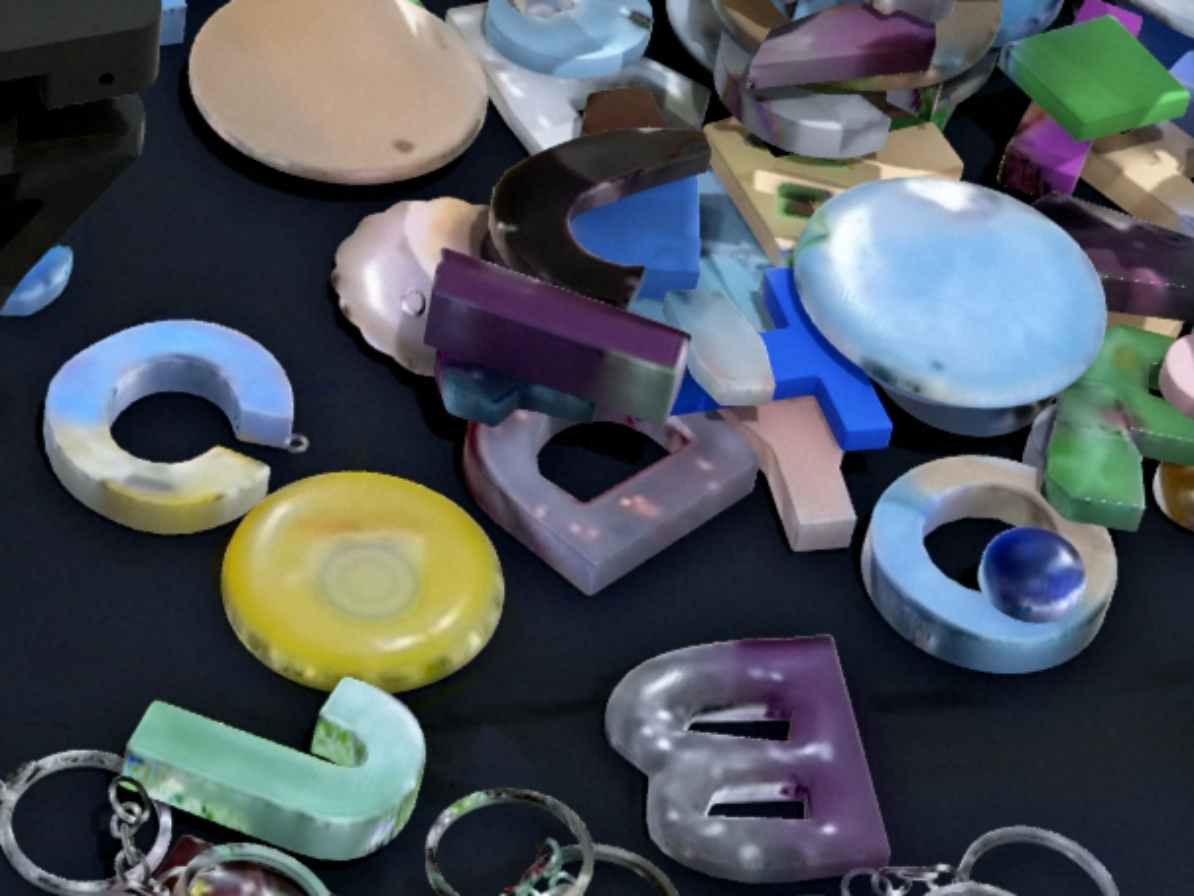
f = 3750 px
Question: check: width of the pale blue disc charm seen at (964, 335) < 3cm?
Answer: no

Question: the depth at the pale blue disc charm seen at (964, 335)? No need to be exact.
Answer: around 68cm

